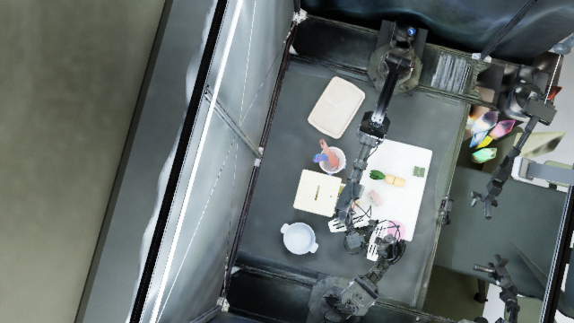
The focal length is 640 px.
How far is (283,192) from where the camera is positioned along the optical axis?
8.324 feet

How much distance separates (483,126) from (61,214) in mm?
1785

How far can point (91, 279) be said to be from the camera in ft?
10.645

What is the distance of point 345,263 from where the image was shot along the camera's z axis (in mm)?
2496

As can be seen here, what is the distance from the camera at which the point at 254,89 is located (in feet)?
6.759

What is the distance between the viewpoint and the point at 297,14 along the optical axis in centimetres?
257.4

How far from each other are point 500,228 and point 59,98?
181.9 centimetres

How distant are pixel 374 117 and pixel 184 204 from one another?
1064 mm

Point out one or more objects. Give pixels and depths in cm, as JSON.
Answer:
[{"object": "orange toy carrot", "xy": [376, 174], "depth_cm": 249.3}, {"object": "tray", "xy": [337, 100], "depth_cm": 256.1}, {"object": "red handled utensil", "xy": [330, 157], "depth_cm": 245.4}, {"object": "wooden drawer box", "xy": [313, 187], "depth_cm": 242.3}, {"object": "light blue bowl", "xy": [305, 237], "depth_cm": 251.2}]

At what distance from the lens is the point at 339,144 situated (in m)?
2.546

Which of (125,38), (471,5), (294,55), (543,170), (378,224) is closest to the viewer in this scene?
(543,170)

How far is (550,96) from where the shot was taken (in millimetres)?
2594

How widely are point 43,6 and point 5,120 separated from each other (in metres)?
0.398

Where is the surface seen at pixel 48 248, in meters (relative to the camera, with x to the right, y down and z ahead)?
(-0.986, 0.358, 2.659)

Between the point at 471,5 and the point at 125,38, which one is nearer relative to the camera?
the point at 471,5

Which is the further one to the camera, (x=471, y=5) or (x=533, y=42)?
(x=533, y=42)

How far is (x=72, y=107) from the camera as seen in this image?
2542 millimetres

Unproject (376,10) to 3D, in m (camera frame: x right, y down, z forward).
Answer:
(0.342, -0.579, 2.460)
